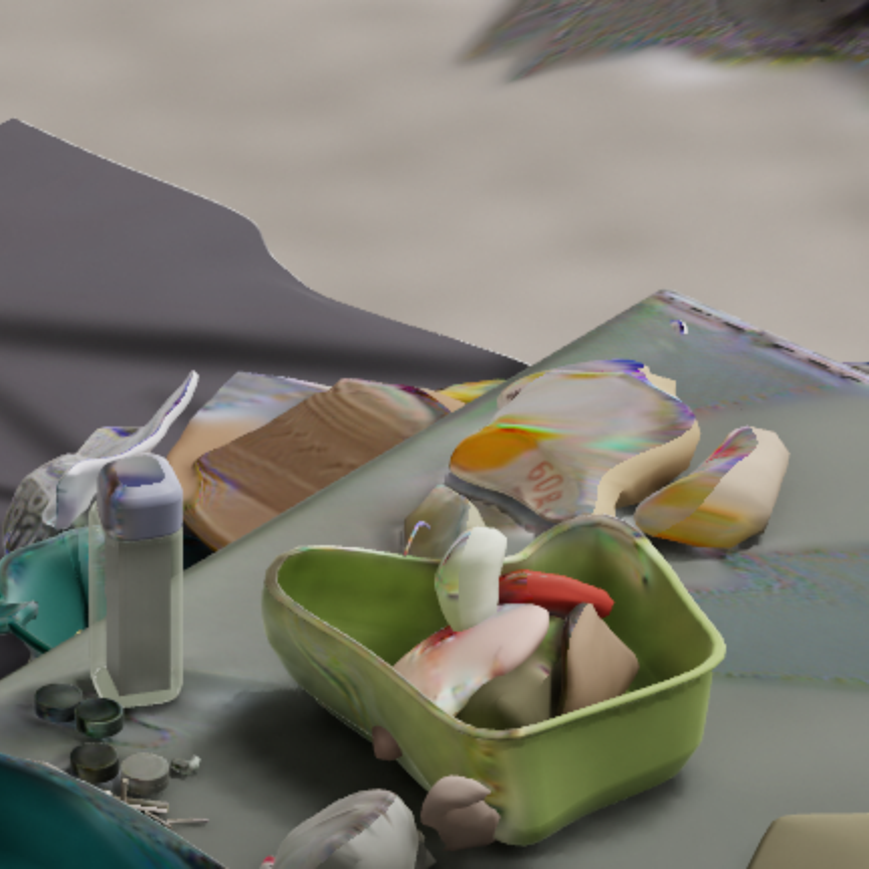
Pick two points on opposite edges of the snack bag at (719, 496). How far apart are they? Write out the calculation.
True size: about 6.6 cm
Edge pixels: (696, 466), (751, 537)
Size in the image = sqrt((751 - 696)^2 + (537 - 466)^2) = 90 px
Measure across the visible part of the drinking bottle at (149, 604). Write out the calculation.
True size: about 6.6 cm
Edge pixels: (88, 604), (183, 604)
Size in the image = 183 - 88 = 95 px
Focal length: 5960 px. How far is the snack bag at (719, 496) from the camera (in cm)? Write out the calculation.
Depth = focal length * true size / size in the image = 5960 * 6.6 / 90 = 437.1 cm
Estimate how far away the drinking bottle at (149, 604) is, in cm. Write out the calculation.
Depth = focal length * true size / size in the image = 5960 * 6.6 / 95 = 414.1 cm
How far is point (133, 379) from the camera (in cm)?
493.2
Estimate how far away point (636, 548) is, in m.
4.12
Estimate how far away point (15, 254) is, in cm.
512.4
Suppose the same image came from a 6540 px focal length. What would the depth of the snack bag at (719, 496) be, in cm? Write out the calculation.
Depth = focal length * true size / size in the image = 6540 * 6.6 / 90 = 479.6 cm
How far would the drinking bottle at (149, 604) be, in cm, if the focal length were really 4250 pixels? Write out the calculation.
Depth = focal length * true size / size in the image = 4250 * 6.6 / 95 = 295.3 cm
